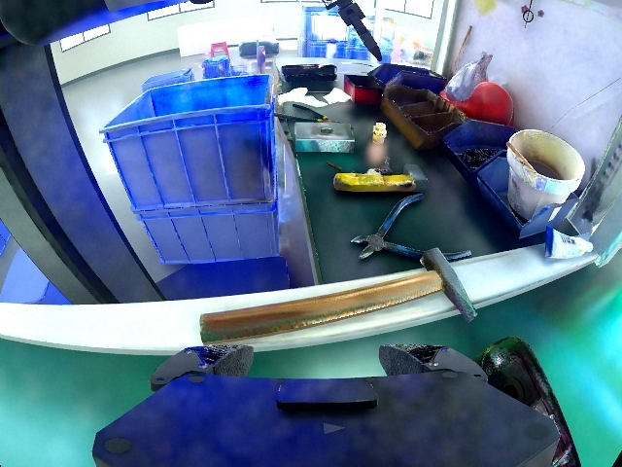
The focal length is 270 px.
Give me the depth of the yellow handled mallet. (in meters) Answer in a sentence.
The depth is 0.389 m.
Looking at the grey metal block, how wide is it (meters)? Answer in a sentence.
I'd put it at 0.102 m.
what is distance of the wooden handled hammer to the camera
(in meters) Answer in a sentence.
It's about 0.247 m away.
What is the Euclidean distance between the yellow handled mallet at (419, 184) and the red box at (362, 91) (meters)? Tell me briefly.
Estimated: 0.384 m.
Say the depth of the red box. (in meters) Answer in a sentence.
It's 0.637 m away.
